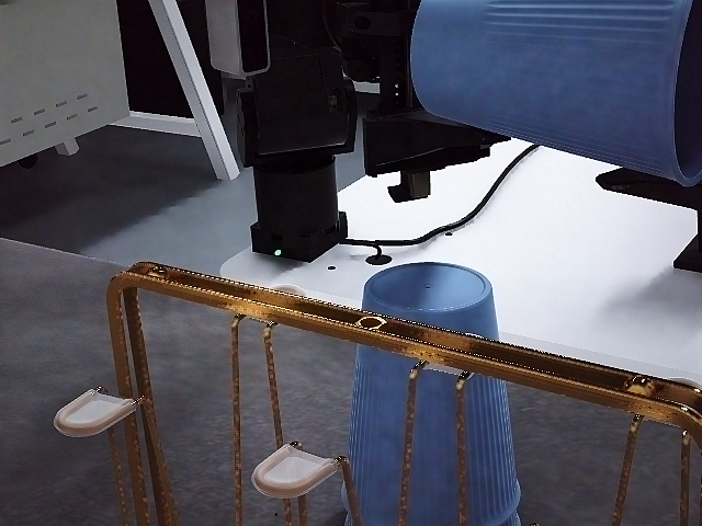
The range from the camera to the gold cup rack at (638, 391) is 33.1cm.
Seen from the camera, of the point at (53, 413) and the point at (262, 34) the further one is the point at (53, 413).
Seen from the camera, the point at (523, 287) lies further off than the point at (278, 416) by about 34.7cm.
